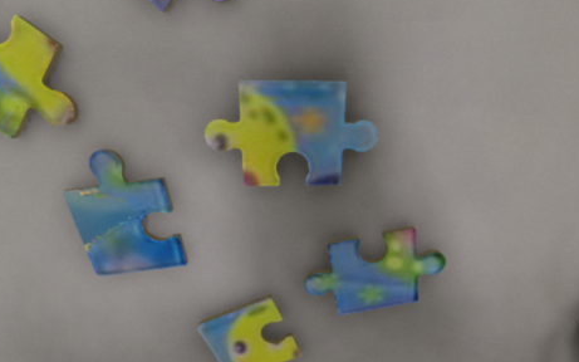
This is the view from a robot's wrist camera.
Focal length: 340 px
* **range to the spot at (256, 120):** 9.8 cm
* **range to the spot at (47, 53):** 9.3 cm
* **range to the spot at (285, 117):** 9.8 cm
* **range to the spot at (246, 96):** 9.6 cm
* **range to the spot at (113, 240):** 10.6 cm
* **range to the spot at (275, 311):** 11.5 cm
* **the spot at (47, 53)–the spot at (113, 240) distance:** 5.3 cm
